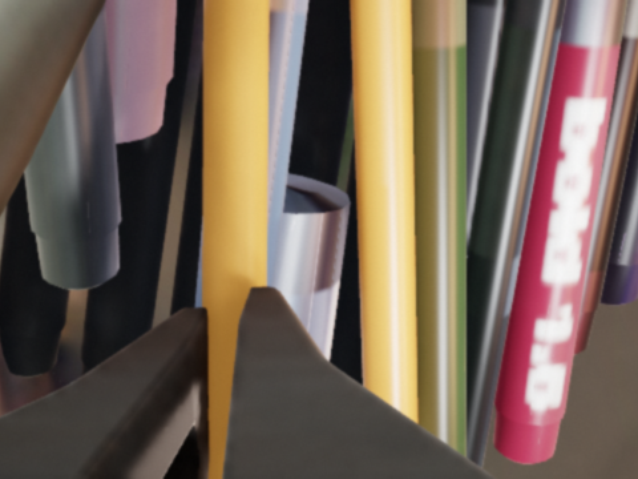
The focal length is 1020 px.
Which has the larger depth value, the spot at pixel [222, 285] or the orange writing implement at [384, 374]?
the orange writing implement at [384, 374]
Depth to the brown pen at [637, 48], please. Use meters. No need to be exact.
0.13 m
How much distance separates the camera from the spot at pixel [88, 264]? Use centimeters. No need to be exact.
13 cm
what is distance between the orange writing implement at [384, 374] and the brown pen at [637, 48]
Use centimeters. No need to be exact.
5 cm
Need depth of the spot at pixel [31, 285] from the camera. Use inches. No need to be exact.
6 in
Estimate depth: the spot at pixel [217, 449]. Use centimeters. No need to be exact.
12 cm
